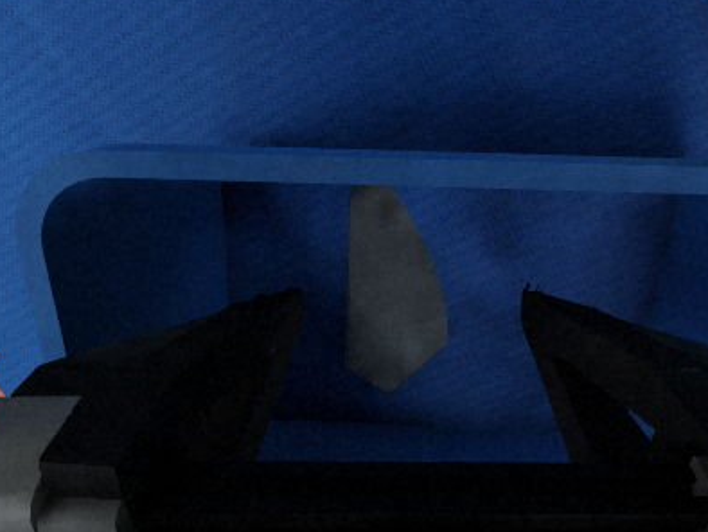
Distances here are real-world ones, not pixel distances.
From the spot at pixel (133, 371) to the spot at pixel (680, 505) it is 0.089m.
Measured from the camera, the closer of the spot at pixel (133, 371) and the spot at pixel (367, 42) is the spot at pixel (133, 371).
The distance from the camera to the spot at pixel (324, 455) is 0.195m.
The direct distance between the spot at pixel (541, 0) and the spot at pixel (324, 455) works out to 0.162m.
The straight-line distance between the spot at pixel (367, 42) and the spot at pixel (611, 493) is 0.130m.
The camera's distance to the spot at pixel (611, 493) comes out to 0.082m.
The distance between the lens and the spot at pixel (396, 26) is 0.152m.
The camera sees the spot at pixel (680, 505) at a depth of 0.076m.
